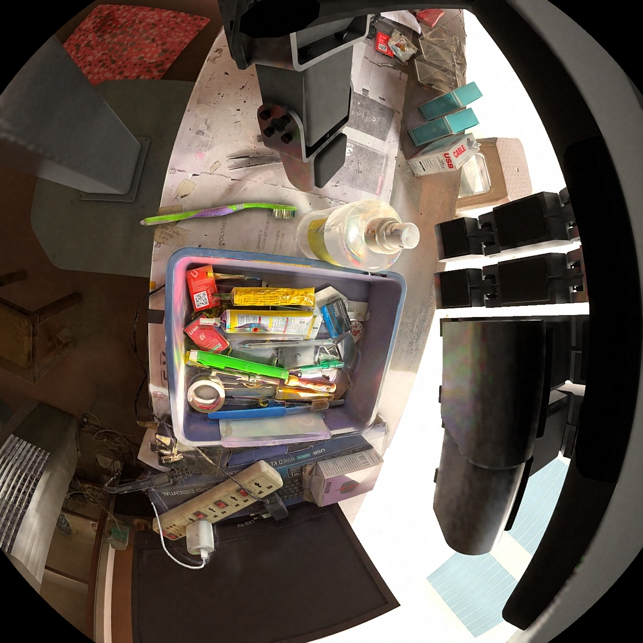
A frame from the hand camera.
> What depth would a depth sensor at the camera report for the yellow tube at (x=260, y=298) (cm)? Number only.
32
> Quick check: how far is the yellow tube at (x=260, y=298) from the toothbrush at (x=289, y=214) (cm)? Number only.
11
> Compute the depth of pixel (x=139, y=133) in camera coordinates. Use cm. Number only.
47
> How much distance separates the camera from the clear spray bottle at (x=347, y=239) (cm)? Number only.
22
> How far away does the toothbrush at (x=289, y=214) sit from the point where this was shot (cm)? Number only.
32
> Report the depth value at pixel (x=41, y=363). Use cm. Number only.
61
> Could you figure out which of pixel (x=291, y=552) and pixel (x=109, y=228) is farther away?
pixel (x=109, y=228)
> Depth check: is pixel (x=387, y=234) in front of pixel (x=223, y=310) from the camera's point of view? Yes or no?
Yes.
